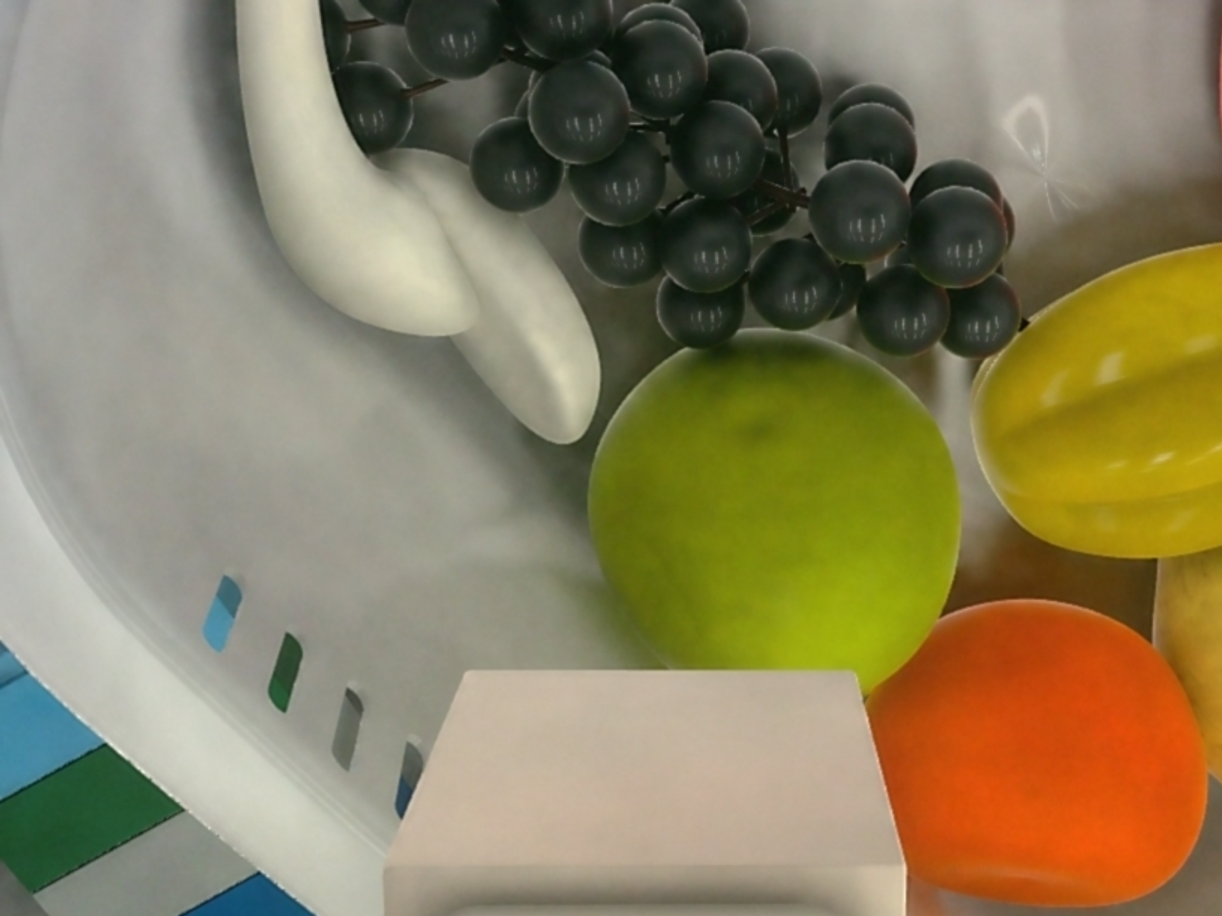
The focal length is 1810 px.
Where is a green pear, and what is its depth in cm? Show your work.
Position in the image: (706, 520)
Edges: (589, 478), (960, 534)
Size in the image = √((960 − 589)² + (534 − 478)²) = 375 px
Real size ≈ 6.8 cm
Depth = focal length × real size ÷ size in the image = 1810 × 6.8 ÷ 375 = 32.8 cm
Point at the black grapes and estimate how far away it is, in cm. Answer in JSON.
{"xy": [768, 96], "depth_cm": 31.2}
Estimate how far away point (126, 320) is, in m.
0.242
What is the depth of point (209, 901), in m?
0.357
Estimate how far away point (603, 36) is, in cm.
29.8
